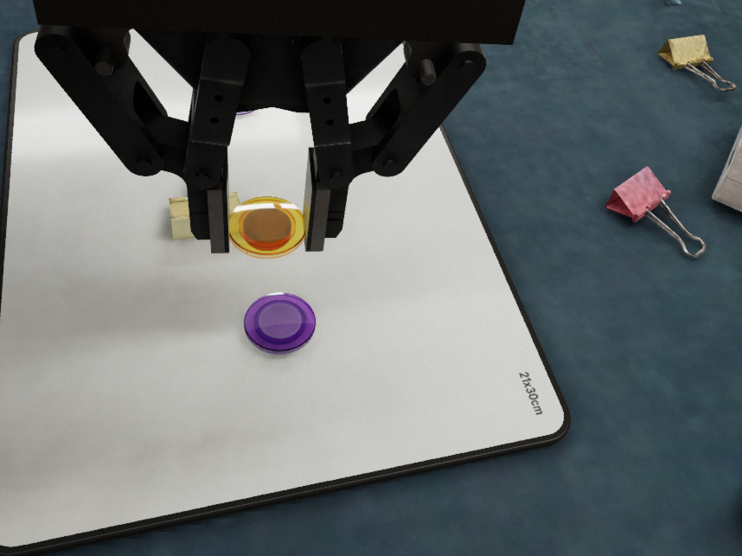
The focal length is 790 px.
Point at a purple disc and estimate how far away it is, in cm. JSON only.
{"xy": [290, 326], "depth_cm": 33.7}
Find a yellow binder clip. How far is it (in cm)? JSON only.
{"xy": [685, 48], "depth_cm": 54.1}
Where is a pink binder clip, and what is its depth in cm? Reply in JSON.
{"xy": [642, 188], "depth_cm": 43.2}
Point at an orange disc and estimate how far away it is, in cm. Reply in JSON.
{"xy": [278, 233], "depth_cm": 30.5}
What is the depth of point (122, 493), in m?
0.285
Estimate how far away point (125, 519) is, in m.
0.279
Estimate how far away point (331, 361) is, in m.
0.336
